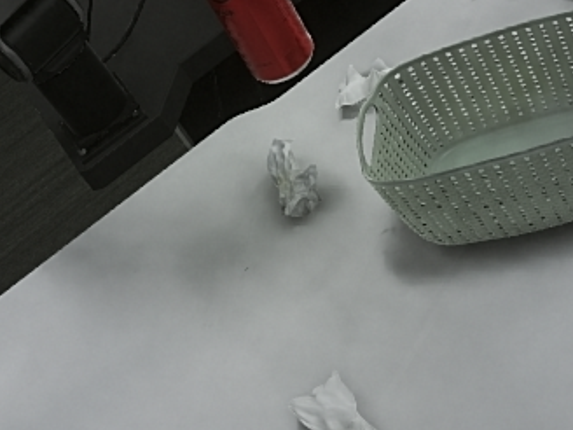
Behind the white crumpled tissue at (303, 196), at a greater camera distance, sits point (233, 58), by 446 mm.
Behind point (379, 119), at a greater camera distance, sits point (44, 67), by 236 mm.
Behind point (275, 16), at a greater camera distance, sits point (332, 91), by 258 mm.
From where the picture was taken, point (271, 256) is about 1085 mm away.
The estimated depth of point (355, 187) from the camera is 1094 mm.
